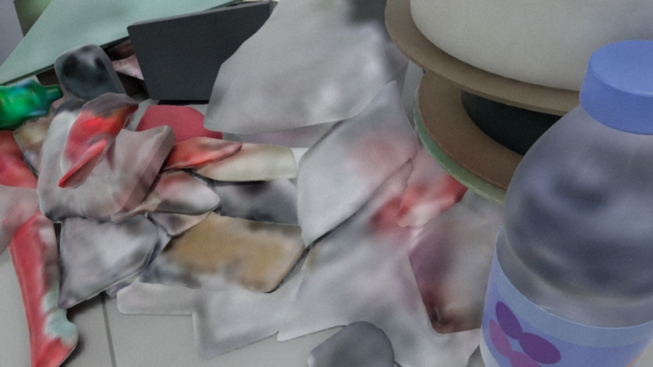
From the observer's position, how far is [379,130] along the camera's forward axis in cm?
33.0

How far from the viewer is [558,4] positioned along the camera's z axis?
0.576 feet

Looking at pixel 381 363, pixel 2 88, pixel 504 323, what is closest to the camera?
pixel 504 323

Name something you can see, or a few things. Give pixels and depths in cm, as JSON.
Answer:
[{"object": "pale grey wrapper", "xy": [162, 301], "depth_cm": 28.9}, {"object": "grey crumpled wrapper", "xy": [113, 248], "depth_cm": 29.6}, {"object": "tan flat rectangle", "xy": [255, 255], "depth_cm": 29.5}]

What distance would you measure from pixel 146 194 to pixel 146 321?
78mm

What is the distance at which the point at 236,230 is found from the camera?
0.304m

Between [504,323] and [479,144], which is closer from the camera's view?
[504,323]

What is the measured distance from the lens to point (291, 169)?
32.8 cm

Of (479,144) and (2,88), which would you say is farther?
(2,88)

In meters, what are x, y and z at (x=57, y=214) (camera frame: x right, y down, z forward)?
(-0.176, 0.020, 0.324)

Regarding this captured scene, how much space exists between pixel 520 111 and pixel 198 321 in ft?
0.675

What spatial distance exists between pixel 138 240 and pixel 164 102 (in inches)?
7.18

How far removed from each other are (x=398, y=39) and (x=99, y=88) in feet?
0.917

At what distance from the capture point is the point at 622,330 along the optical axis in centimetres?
16.9

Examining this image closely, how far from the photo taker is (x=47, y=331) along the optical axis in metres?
0.266

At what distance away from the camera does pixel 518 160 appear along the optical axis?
0.263 m

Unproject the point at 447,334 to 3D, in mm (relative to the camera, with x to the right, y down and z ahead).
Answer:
(59, 74, 244)

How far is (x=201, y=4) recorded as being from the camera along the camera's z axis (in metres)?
0.458
